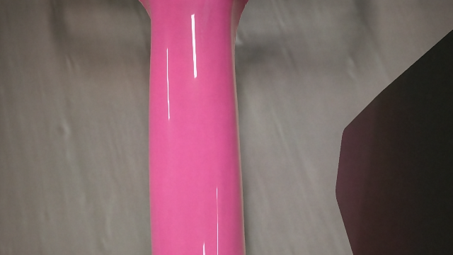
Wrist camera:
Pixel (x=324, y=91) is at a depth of 16.7 cm.
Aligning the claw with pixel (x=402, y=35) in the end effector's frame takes 6.7 cm to the right and 1.5 cm down.
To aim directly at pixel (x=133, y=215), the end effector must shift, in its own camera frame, down.
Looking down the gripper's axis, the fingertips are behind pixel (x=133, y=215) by 6.0 cm.
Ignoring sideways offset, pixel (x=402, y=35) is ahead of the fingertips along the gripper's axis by 9.8 cm.
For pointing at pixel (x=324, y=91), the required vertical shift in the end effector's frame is down.
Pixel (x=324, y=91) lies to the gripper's right.
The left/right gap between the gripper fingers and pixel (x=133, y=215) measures 1.8 cm to the left.
